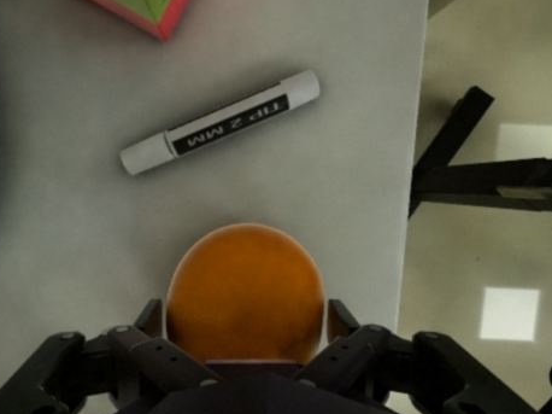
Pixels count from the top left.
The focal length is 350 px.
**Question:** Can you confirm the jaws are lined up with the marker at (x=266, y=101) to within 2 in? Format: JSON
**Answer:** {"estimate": false}

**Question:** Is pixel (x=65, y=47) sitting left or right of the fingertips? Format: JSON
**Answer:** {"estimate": "left"}

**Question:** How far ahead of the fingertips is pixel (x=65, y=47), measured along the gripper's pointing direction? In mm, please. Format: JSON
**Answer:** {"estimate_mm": 29}

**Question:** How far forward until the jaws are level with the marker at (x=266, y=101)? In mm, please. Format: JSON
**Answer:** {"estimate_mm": 12}

